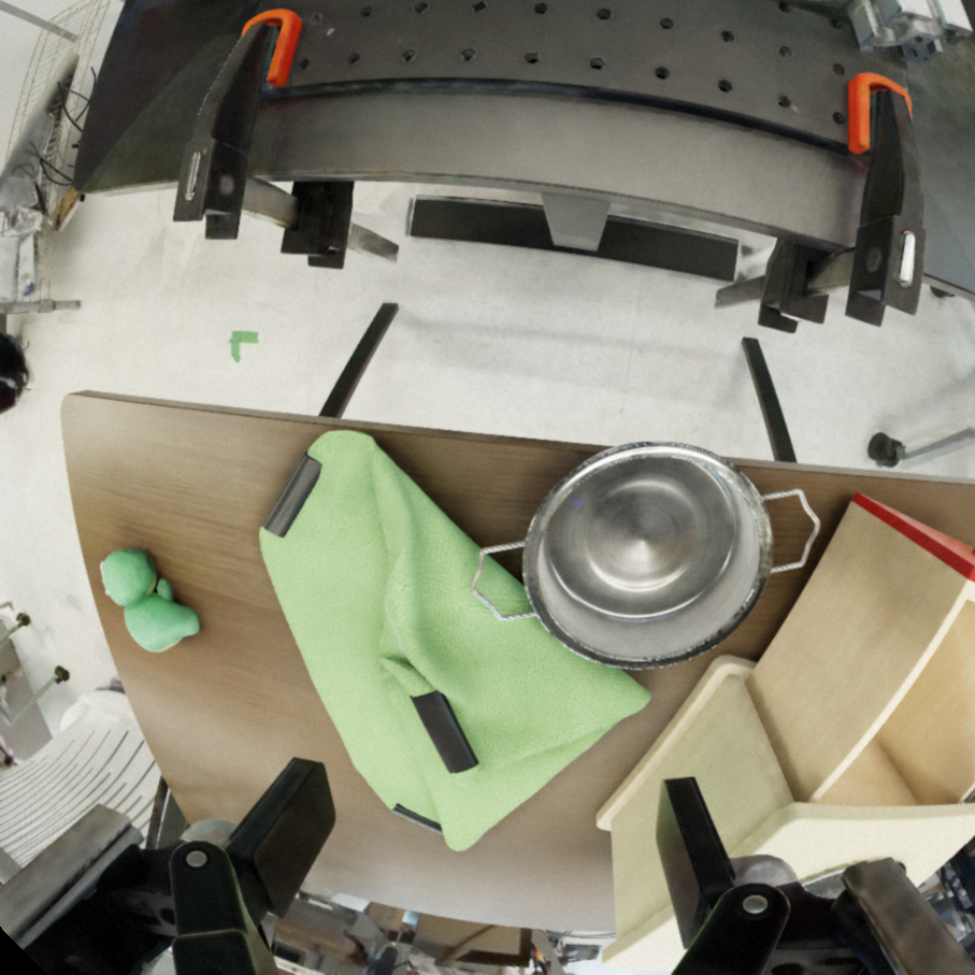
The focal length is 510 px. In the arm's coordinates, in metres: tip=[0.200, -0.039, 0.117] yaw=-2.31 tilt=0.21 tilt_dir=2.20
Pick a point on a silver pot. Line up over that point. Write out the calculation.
Silver pot: pixel (664, 556)
Spot straight below the gripper: (529, 570)
Offset right in the picture ≈ 0.061 m
Offset up in the picture ≈ 0.008 m
Picture right, in the arm's axes = (cos(yaw), sin(yaw)) = (cos(-2.31), sin(-2.31)) = (-0.674, -0.739)
Picture up, in the arm's axes = (-sin(yaw), cos(yaw)) = (0.739, -0.674)
Move = offset right × picture right + offset up × picture up = 0.061 × (-0.674, -0.739) + 0.008 × (0.739, -0.674) = (-0.035, -0.050) m
Target = tip + move = (0.200, -0.039) + (-0.035, -0.050) = (0.165, -0.089) m
Distance to move = √((-0.035)² + (-0.050)²) = 0.061 m
Lined up already (within 0.02 m)? 0.061 ≥ 0.02, so no
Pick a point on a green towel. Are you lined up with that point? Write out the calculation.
Green towel: pixel (486, 684)
Spot straight below the gripper: (529, 570)
Offset right in the picture ≈ -0.022 m
Offset up in the picture ≈ -0.061 m
Picture right, in the arm's axes = (cos(yaw), sin(yaw)) = (cos(-2.31), sin(-2.31)) = (-0.674, -0.739)
Picture up, in the arm's axes = (-sin(yaw), cos(yaw)) = (0.739, -0.674)
Move = offset right × picture right + offset up × picture up = -0.022 × (-0.674, -0.739) + (-0.061) × (0.739, -0.674) = (-0.030, 0.057) m
Target = tip + move = (0.200, -0.039) + (-0.030, 0.057) = (0.170, 0.018) m
Distance to move = √((-0.030)² + 0.057²) = 0.064 m
Lined up (within 0.02 m)? 0.064 ≥ 0.02, so no
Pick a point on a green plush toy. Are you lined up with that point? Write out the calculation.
Green plush toy: pixel (163, 628)
Spot straight below the gripper: (529, 570)
Offset right in the picture ≈ -0.212 m
Offset up in the picture ≈ -0.049 m
Picture right, in the arm's axes = (cos(yaw), sin(yaw)) = (cos(-2.31), sin(-2.31)) = (-0.674, -0.739)
Picture up, in the arm's axes = (-sin(yaw), cos(yaw)) = (0.739, -0.674)
Move = offset right × picture right + offset up × picture up = -0.212 × (-0.674, -0.739) + (-0.049) × (0.739, -0.674) = (0.107, 0.190) m
Target = tip + move = (0.200, -0.039) + (0.107, 0.190) = (0.307, 0.151) m
Distance to move = √(0.107² + 0.190²) = 0.218 m
Lined up (within 0.02 m)? 0.218 ≥ 0.02, so no
